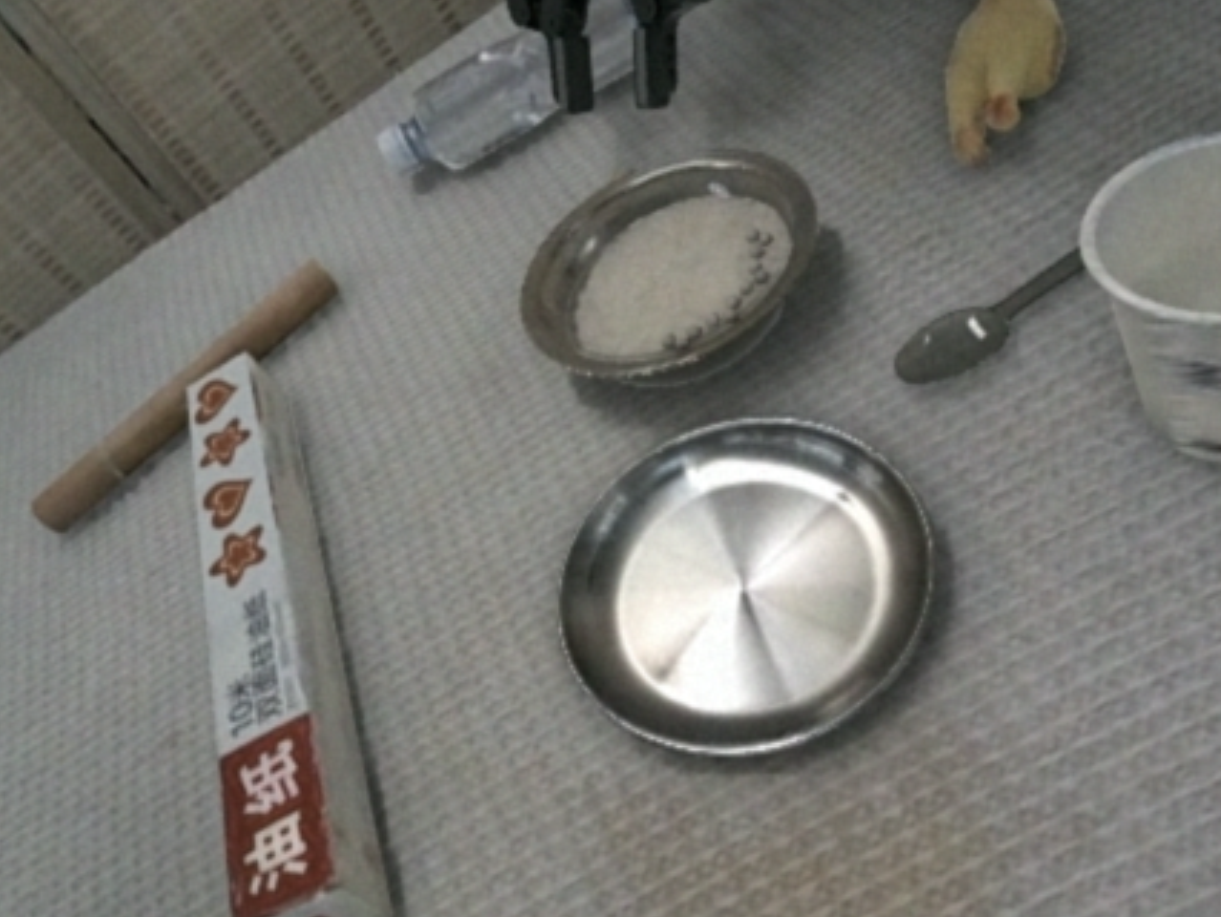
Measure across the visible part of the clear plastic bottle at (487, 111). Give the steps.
Real span ≈ 5.3 cm
Endpoints: (460, 63), (505, 143)
Apparent span = sqrt((505 - 460)^2 + (143 - 63)^2) = 92 px
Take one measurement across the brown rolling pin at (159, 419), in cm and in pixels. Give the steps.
Real span ≈ 22.5 cm
Endpoints: (41, 524), (328, 272)
Apparent span = sqrt((328 - 41)^2 + (524 - 272)^2) = 382 px
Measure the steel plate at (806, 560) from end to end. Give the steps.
Real span ≈ 14.0 cm
Endpoints: (556, 586), (937, 586)
Apparent span = 937 - 556 = 381 px
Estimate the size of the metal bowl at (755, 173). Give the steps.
Real span ≈ 13.6 cm
Endpoints: (530, 343), (816, 200)
Apparent span = sqrt((816 - 530)^2 + (343 - 200)^2) = 320 px
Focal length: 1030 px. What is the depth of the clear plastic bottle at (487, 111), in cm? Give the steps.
Distance from the camera = focal length * real span / apparent span = 1030 * 5.3 / 92 = 59.3 cm
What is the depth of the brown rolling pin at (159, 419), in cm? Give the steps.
Distance from the camera = focal length * real span / apparent span = 1030 * 22.5 / 382 = 60.7 cm
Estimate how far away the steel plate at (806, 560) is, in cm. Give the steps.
Distance from the camera = focal length * real span / apparent span = 1030 * 14.0 / 381 = 37.8 cm
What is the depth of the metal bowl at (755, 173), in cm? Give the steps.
Distance from the camera = focal length * real span / apparent span = 1030 * 13.6 / 320 = 43.8 cm
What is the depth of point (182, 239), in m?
0.781
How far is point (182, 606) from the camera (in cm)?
53.1
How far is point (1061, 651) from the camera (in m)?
0.322
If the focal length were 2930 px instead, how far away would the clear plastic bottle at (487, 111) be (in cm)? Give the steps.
Distance from the camera = focal length * real span / apparent span = 2930 * 5.3 / 92 = 168.8 cm
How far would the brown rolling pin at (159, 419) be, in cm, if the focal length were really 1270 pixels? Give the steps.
Distance from the camera = focal length * real span / apparent span = 1270 * 22.5 / 382 = 74.8 cm
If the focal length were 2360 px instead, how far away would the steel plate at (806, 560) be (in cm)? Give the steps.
Distance from the camera = focal length * real span / apparent span = 2360 * 14.0 / 381 = 86.7 cm
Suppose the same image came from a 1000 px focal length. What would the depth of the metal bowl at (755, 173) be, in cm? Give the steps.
Distance from the camera = focal length * real span / apparent span = 1000 * 13.6 / 320 = 42.5 cm
